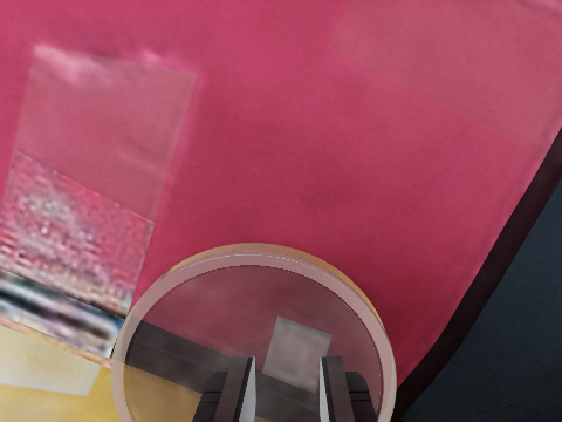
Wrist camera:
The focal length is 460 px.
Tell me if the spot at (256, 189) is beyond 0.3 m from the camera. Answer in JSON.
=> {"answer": false}
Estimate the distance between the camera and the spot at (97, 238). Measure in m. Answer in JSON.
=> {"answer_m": 0.159}
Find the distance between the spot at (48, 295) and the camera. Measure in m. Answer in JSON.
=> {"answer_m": 0.165}
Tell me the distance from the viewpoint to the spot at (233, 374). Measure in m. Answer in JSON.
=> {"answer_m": 0.139}
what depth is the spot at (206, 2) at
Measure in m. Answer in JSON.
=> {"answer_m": 0.142}
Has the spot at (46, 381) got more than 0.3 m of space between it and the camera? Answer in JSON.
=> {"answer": false}
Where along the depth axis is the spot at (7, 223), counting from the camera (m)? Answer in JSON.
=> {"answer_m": 0.160}
